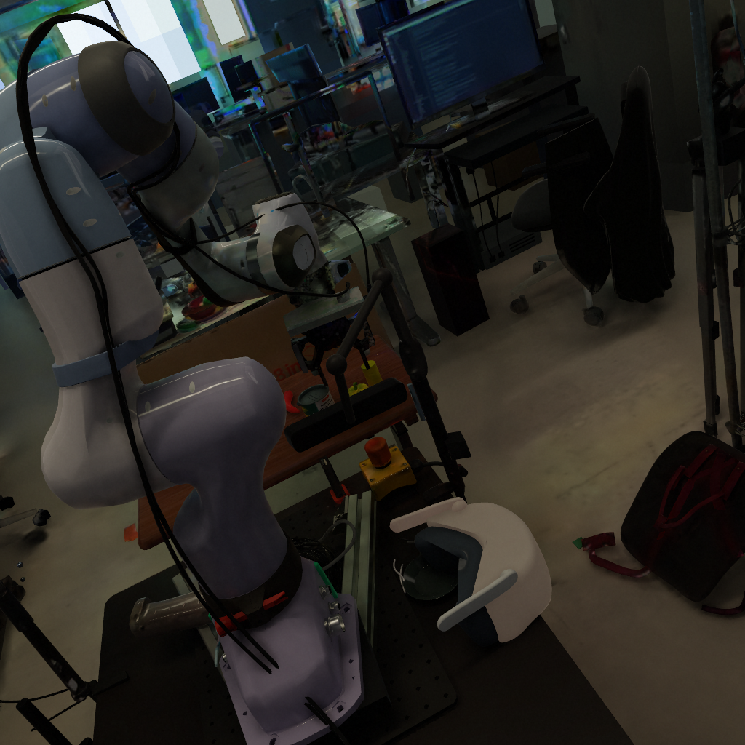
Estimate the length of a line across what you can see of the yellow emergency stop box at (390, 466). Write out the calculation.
True size ≈ 11.6 cm
Edge pixels: (374, 437), (408, 498)
Size in the image = √((408 − 374)² + (498 − 437)²) = 70 px
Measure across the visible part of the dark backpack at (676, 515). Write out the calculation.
True size ≈ 28.5 cm
Edge pixels: (642, 483), (731, 566)
Size in the image = √((731 − 642)² + (566 − 483)²) = 122 px
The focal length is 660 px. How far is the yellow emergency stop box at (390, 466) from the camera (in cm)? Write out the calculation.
Distance from the camera = focal length × true size / size in the image = 660 × 11.6 / 70 = 109.4 cm
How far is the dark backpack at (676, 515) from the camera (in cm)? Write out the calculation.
Distance from the camera = focal length × true size / size in the image = 660 × 28.5 / 122 = 154.2 cm
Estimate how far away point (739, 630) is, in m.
1.441
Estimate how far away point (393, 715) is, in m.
0.757
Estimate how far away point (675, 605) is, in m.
1.541
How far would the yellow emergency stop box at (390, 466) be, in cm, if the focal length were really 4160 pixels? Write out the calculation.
Distance from the camera = focal length × true size / size in the image = 4160 × 11.6 / 70 = 689.4 cm
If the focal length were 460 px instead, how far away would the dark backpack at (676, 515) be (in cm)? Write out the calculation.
Distance from the camera = focal length × true size / size in the image = 460 × 28.5 / 122 = 107.5 cm
